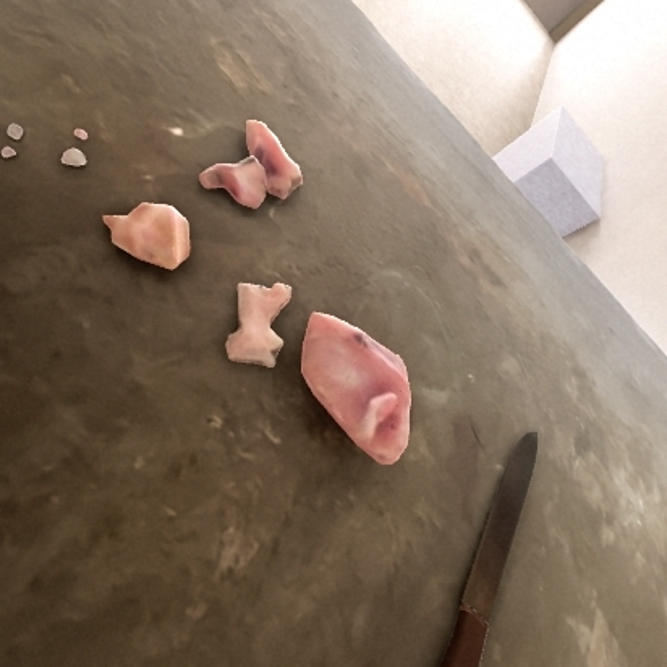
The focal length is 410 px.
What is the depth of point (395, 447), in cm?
22.7
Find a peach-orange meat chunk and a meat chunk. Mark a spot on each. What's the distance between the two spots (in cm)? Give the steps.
Peach-orange meat chunk: at (165, 240), depth ≈ 23.2 cm
Meat chunk: at (267, 144), depth ≈ 29.3 cm
Offset across the image ≈ 10.2 cm
Depth offset = 29.3 - 23.2 = 6.1 cm
Distance = √(offset across the image² + depth offset²) = √(10.2² + 6.1²) = 11.9 cm
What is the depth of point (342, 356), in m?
0.23
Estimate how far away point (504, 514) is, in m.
0.32
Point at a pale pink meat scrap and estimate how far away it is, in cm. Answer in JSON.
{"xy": [256, 311], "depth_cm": 25.9}
